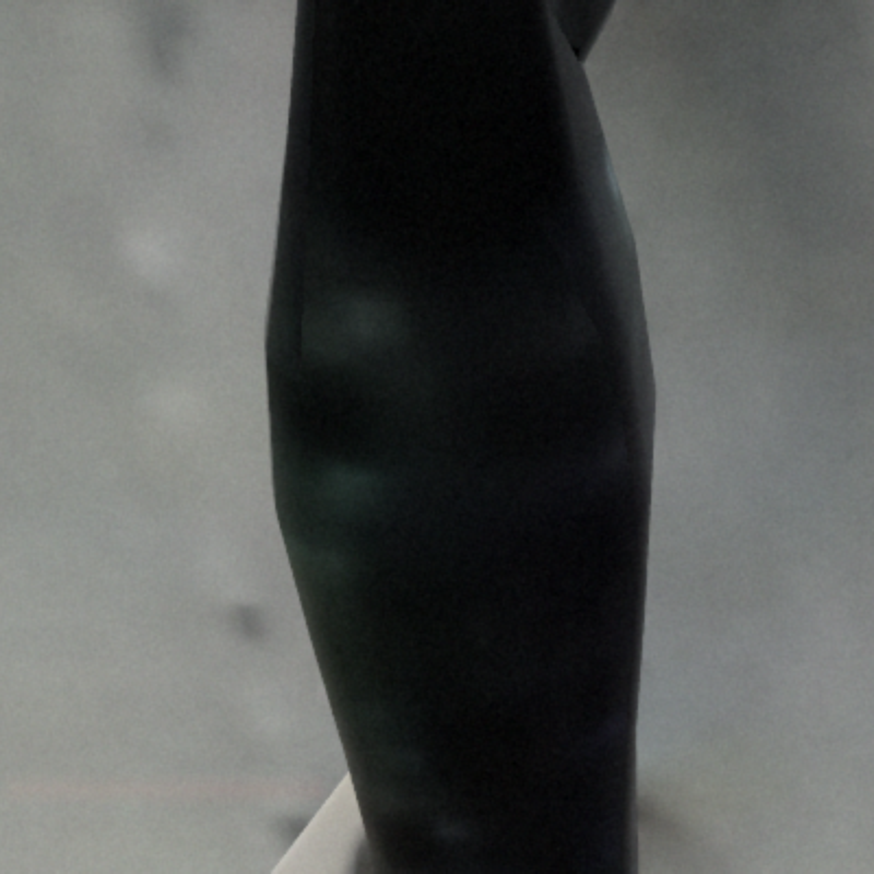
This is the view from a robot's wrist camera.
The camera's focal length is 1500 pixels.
Could you work out how far sideways the hand has to go to line up with the point at (90,835)?
Left 4.1 inches
Along the approach axis only, how far from the fingertips to the point at (90,835)?
2.6 inches
What's the planar correction from the current tool axis to the point at (221,418)?
Left 2.4 inches, then up 1.9 inches
what's the side-to-side gap from the fingers to the point at (293,750)
Left 2.5 inches
How far above or below the gripper's pointing line does the point at (90,835) sit in the in-hand camera?
Down 1.4 inches
